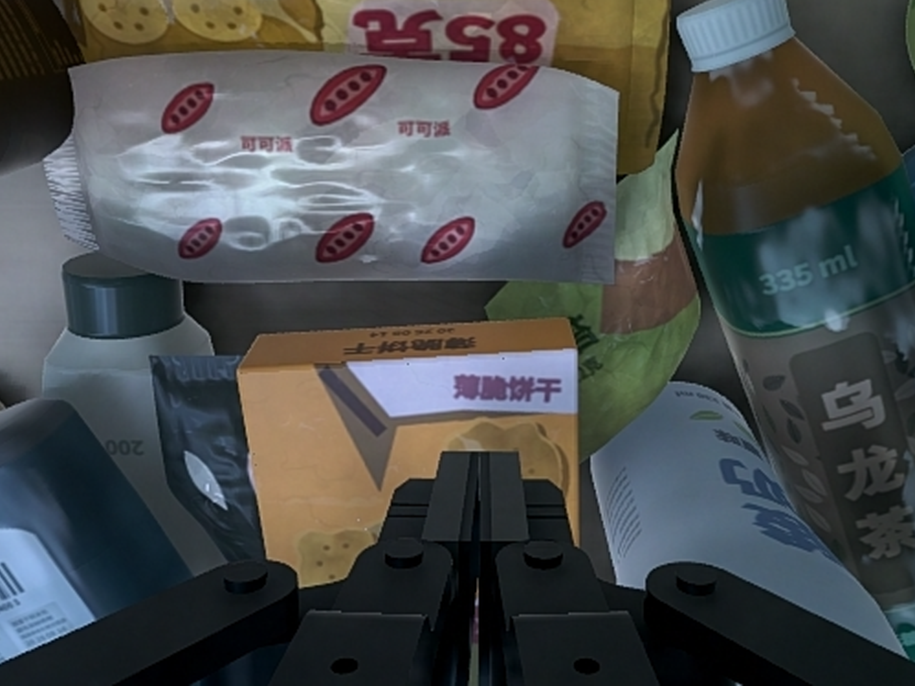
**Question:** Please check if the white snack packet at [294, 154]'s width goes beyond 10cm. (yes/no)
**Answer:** No

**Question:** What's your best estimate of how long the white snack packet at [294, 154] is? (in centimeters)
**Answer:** It's 16.2cm long.

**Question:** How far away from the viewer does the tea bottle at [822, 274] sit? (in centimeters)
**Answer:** Roughly 24.0cm from the viewpoint.

